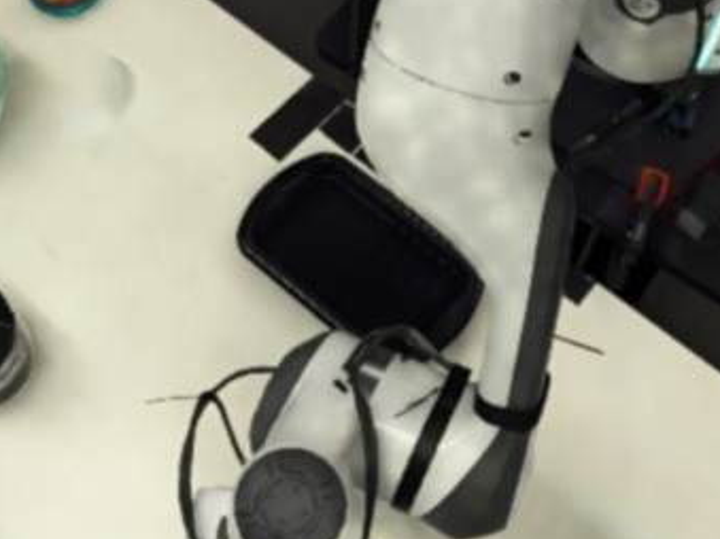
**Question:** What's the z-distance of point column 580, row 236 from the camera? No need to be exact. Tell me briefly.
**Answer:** Depth: 156 centimeters.

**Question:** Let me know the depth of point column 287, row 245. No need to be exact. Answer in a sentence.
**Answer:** I'd say 113 centimeters.

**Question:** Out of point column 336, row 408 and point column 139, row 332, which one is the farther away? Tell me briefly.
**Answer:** Looks like point column 139, row 332.

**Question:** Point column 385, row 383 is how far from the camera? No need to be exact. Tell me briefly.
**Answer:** Approximately 70 centimeters.

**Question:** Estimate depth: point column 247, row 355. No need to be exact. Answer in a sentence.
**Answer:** That's 108 centimeters.

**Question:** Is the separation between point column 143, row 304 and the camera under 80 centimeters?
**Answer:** No.

